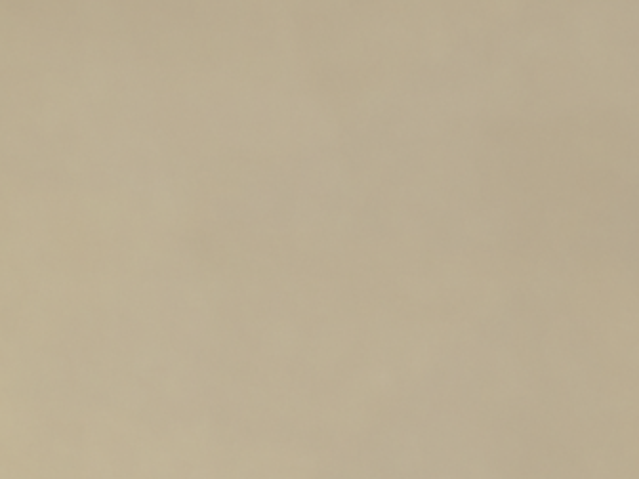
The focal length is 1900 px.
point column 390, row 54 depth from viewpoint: 11 centimeters
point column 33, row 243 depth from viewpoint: 13 centimeters
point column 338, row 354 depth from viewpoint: 12 centimeters
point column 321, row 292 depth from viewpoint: 12 centimeters
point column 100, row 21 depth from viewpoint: 11 centimeters
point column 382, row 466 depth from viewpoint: 12 centimeters
